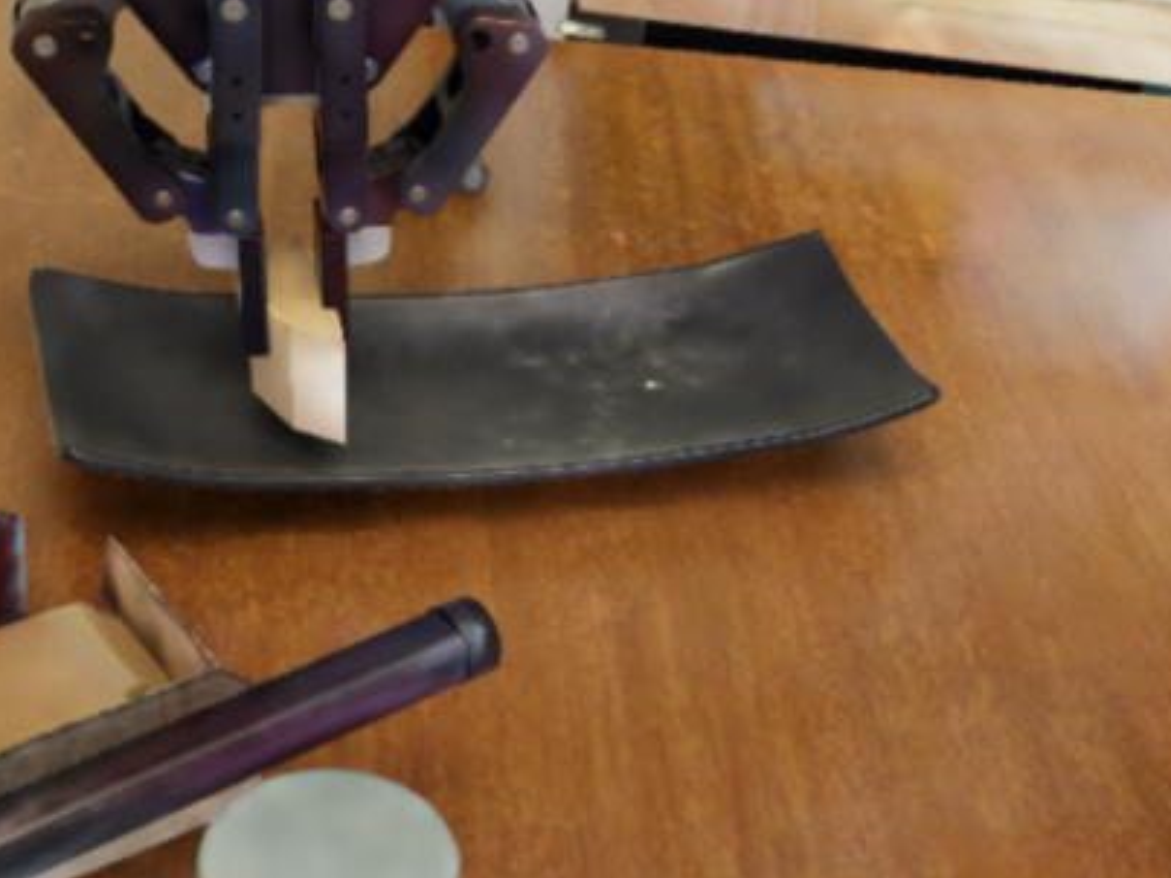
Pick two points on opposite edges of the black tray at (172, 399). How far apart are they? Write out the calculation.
Real span: about 25.7 cm
Edges: (44, 385), (897, 346)
Span in the image = sqrt((897 - 44)^2 + (385 - 346)^2) = 854 px
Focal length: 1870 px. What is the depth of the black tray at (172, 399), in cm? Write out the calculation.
Distance = focal length * real span / span in the image = 1870 * 25.7 / 854 = 56.3 cm
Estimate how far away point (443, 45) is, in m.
0.78
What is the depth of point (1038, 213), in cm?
74.1
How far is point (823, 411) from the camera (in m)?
0.57
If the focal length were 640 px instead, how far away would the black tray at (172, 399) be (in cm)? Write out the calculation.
Distance = focal length * real span / span in the image = 640 * 25.7 / 854 = 19.3 cm
